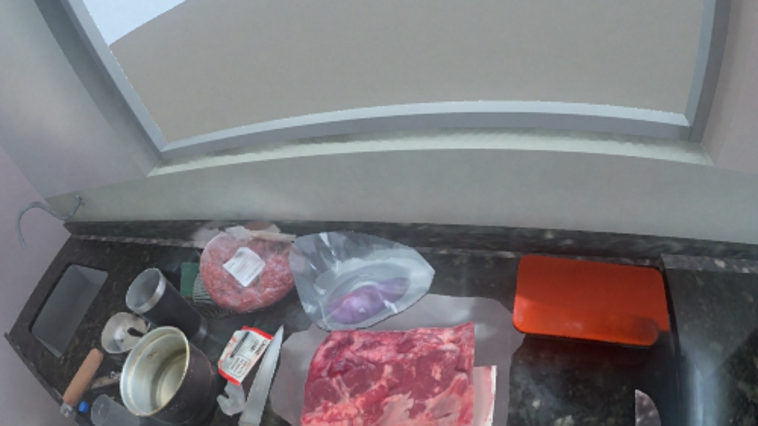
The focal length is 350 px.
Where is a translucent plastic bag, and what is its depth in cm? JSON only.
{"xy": [355, 299], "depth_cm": 55.6}
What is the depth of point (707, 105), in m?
0.320
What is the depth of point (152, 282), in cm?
65.5
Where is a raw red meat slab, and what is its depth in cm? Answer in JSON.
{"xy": [361, 399], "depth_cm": 45.2}
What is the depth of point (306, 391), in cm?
49.3
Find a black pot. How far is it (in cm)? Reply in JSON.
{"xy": [167, 360], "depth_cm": 63.5}
